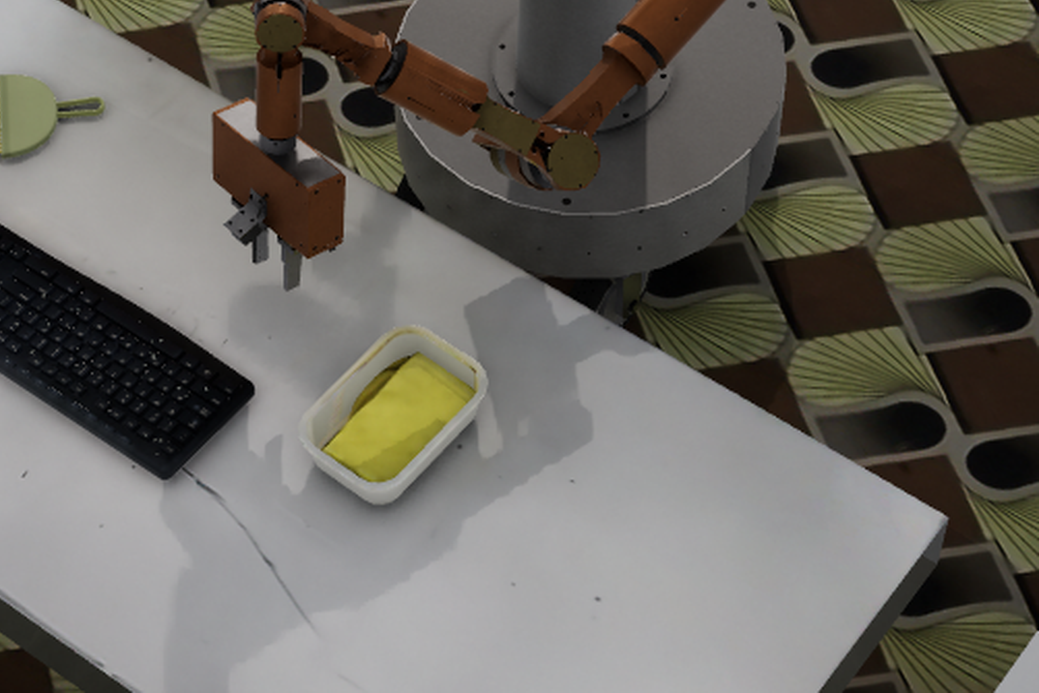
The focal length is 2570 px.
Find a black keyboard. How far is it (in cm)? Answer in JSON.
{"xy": [100, 389], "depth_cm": 258.5}
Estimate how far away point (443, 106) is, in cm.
244.3
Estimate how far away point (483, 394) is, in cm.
251.9
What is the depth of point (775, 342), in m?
3.671
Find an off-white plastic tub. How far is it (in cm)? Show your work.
Location: (313, 431)
Endpoints: (330, 475), (457, 348)
Span in the image = sqrt((457 - 330)**2 + (475 - 348)**2) = 180 px
Real span ~ 18.1 cm
Distance = focal length * real span / span in the image = 2570 * 18.1 / 180 = 258.4 cm
